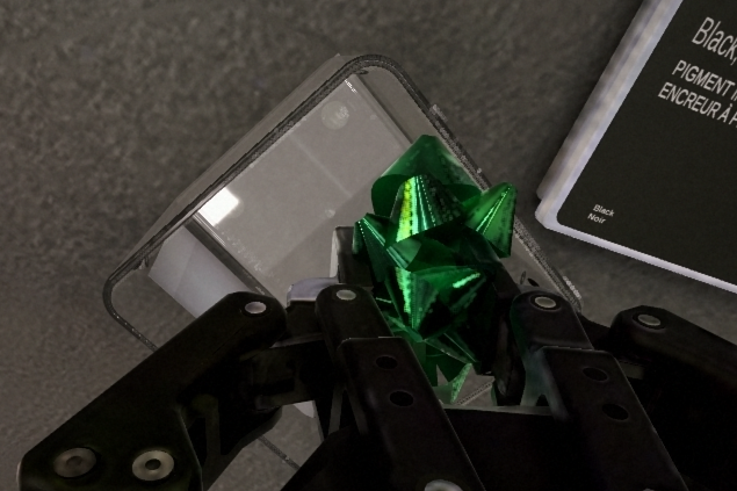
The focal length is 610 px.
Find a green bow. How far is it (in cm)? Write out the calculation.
Location: (411, 215)
Opposite edges: (352, 247), (492, 283)
Size in pixels = sqrt((492 - 352)^2 + (283 - 247)^2) = 145 px
True size ≈ 3.2 cm
Depth = focal length * true size / size in pixels = 610 * 3.2 / 145 = 13.5 cm
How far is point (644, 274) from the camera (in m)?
0.26
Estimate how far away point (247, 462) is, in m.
0.30
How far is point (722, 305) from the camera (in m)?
0.26
